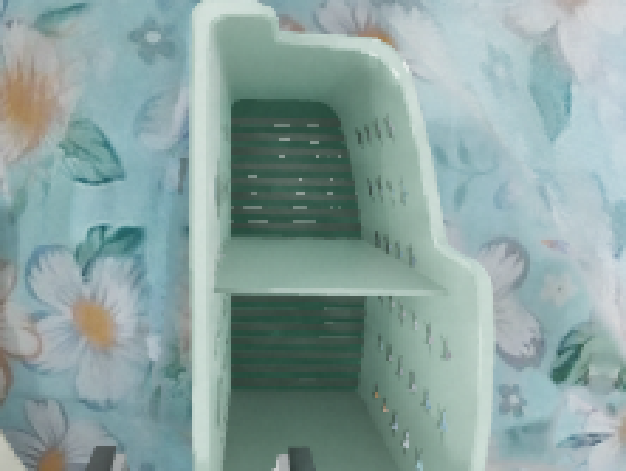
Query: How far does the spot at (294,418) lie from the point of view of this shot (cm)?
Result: 24.7
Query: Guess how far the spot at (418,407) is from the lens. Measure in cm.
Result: 19.1
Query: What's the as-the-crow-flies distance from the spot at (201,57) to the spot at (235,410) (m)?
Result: 0.162
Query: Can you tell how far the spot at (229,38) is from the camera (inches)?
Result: 5.9
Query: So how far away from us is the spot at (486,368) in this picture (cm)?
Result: 14.1
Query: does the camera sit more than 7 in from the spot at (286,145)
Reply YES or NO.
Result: YES
